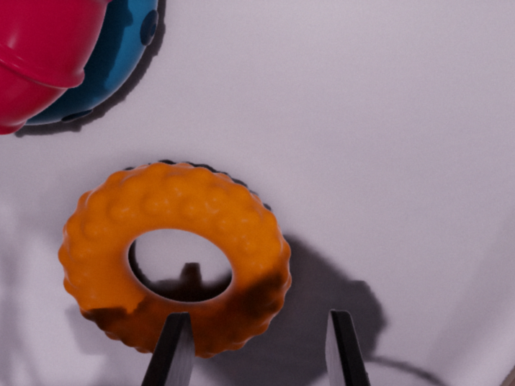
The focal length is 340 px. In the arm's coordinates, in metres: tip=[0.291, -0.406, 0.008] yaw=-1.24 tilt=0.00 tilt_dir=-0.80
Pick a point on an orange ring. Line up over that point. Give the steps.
Orange ring: pixel (143, 189)
Spot straight below the gripper: (261, 298)
Offset right in the picture: about -0.037 m
Offset up in the picture: about 0.043 m
Picture right, in the arm's axes = (cos(yaw), sin(yaw)) = (cos(-1.24), sin(-1.24)) = (0.325, -0.946)
Picture up, in the arm's axes = (-sin(yaw), cos(yaw)) = (0.946, 0.325)
Move = offset right * picture right + offset up * picture up = -0.037 * (0.325, -0.946) + 0.043 * (0.946, 0.325) = (0.029, 0.049) m
Goal = tip + move = (0.291, -0.406) + (0.029, 0.049) = (0.320, -0.357) m
Distance to move = sqrt(0.029^2 + 0.049^2) = 0.057 m
Lined up before moving (within 0.02 m)? 0.057 >= 0.02, so no
